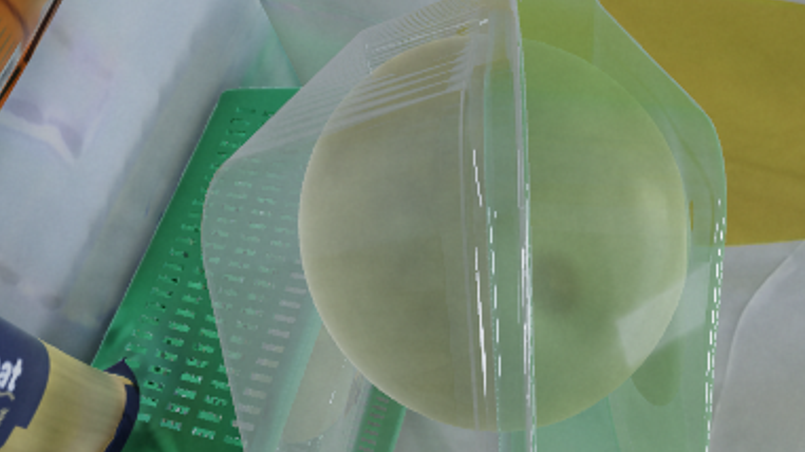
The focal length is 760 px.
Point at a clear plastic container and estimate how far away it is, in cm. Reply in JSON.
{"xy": [391, 243], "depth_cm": 9.1}
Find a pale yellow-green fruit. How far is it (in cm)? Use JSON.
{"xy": [423, 58], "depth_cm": 12.6}
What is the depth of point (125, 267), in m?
0.372
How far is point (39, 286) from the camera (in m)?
0.312
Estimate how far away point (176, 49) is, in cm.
37.0
